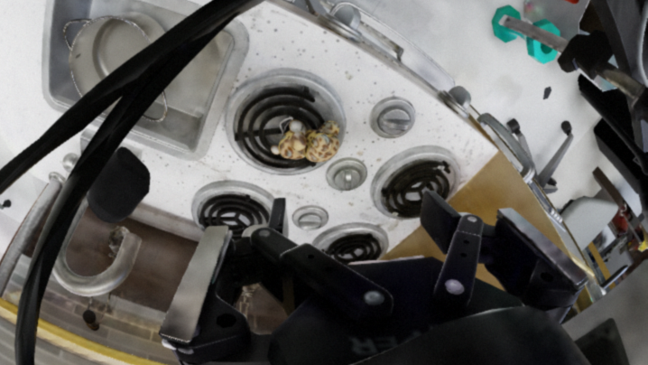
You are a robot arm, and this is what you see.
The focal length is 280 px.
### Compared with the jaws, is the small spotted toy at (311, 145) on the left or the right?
left

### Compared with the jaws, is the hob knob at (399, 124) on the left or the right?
right

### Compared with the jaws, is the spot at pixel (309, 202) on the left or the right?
left

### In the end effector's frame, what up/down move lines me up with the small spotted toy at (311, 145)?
11 mm up

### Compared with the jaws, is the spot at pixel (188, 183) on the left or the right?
left

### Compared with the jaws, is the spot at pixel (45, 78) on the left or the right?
left

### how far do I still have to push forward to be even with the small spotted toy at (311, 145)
97 mm

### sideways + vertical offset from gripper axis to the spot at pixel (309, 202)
20 mm left and 96 mm down

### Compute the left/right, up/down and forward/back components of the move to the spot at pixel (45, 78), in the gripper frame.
354 mm left, 109 mm up and 112 mm forward

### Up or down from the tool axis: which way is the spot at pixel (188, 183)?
down

